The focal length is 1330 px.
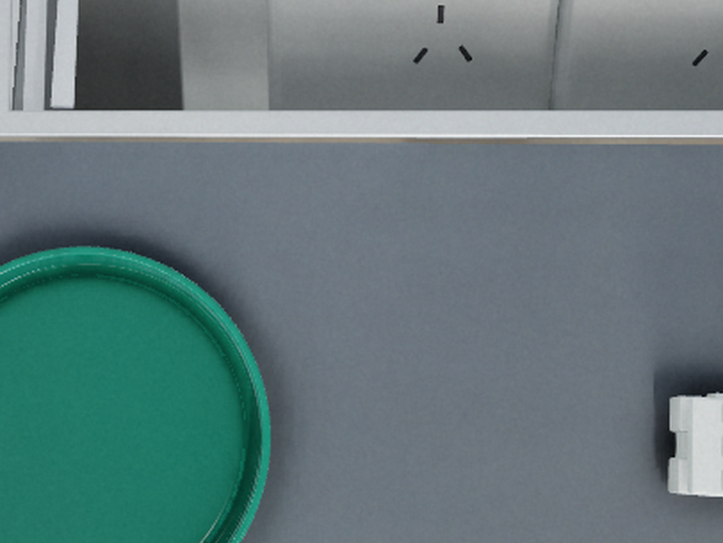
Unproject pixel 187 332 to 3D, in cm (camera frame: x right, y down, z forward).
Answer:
(-4.2, 1.5, 32.4)

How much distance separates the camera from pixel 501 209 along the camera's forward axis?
33.5 cm

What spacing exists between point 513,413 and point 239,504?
7.0 cm

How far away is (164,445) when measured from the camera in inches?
12.58

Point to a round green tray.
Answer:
(113, 380)

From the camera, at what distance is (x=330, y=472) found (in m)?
0.324

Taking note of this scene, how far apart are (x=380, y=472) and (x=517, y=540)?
3.6 cm

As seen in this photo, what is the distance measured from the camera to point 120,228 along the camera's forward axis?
1.083ft

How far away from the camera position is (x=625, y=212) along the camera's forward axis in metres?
0.336

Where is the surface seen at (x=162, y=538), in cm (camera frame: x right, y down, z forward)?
(-4.7, 6.4, 31.7)

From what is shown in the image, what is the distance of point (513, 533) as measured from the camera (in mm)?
324

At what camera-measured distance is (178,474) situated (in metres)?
0.319

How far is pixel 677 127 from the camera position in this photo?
13.31 inches

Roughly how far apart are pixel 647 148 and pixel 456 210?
5.0 centimetres

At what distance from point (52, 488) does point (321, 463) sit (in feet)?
0.213
